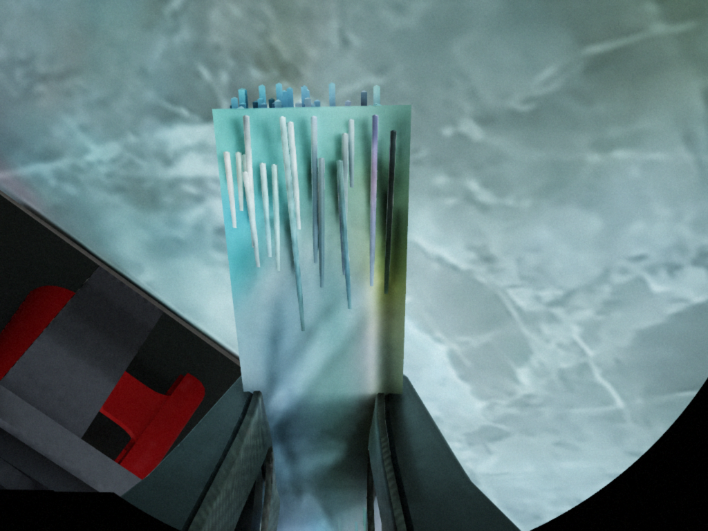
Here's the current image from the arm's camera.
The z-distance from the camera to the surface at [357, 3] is 171 millimetres.
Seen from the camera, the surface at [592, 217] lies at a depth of 192 millimetres.
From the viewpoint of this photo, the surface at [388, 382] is 100 millimetres away.
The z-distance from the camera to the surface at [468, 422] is 242 millimetres.
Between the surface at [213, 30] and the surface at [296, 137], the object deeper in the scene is the surface at [213, 30].
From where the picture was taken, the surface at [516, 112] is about 180 millimetres away.
